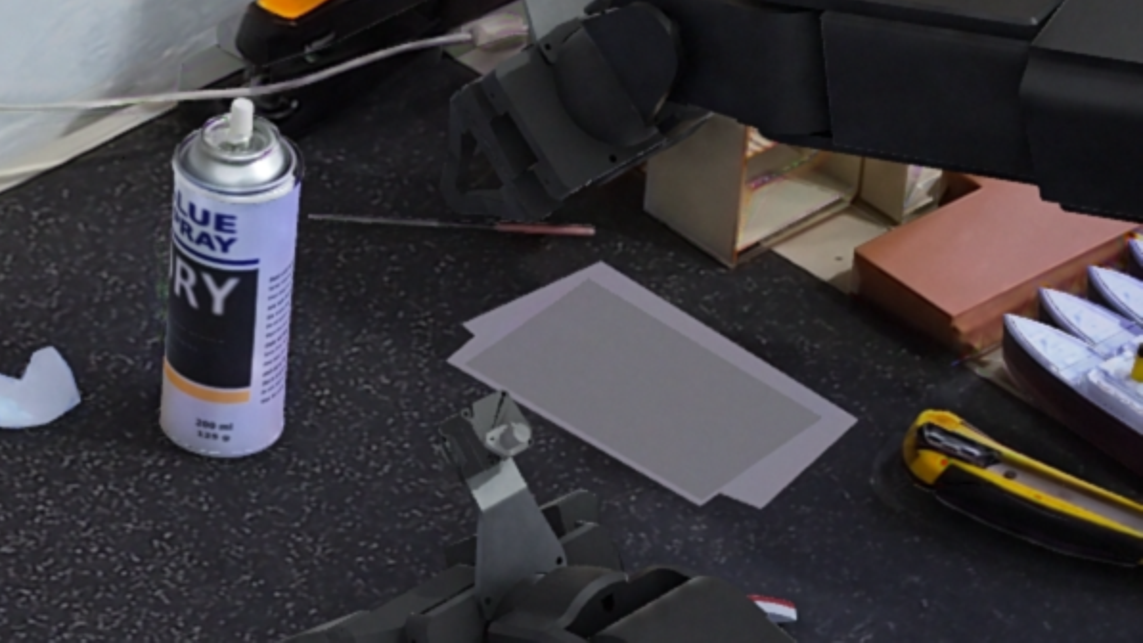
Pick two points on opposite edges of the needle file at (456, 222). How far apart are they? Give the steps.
Actual span ≈ 13.0 cm
Edges: (308, 215), (595, 230)
Span in the image = √((595 − 308)² + (230 − 215)²) = 287 px
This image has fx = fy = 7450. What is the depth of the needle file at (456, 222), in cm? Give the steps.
Depth = focal length × actual span ÷ span in the image = 7450 × 13.0 ÷ 287 = 337.5 cm
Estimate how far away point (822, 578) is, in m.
3.185
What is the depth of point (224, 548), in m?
3.182
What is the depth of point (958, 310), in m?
3.308
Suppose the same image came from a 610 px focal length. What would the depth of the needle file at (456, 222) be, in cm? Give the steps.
Depth = focal length × actual span ÷ span in the image = 610 × 13.0 ÷ 287 = 27.6 cm
